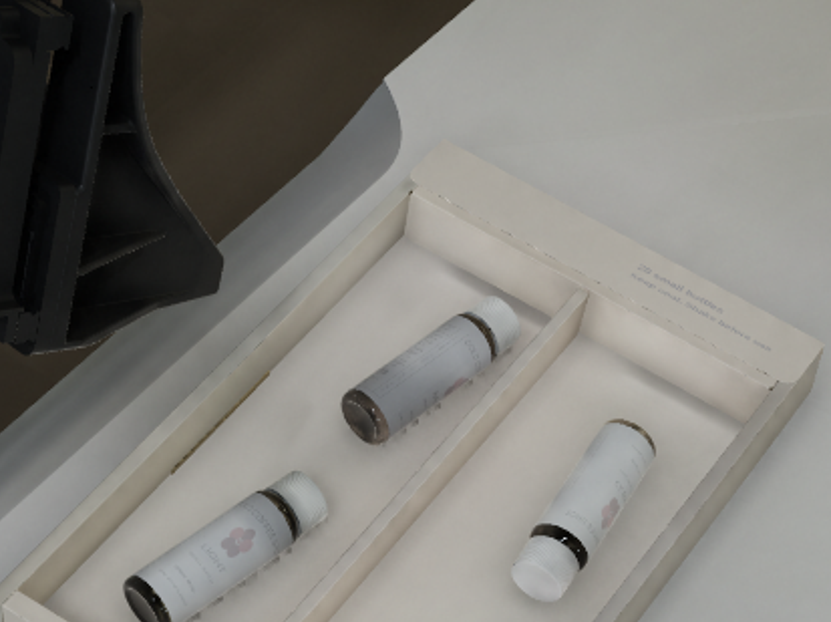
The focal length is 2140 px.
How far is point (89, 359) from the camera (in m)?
0.842
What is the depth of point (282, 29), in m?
1.980
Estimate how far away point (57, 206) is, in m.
0.556
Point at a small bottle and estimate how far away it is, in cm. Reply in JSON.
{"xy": [423, 361], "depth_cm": 81.5}
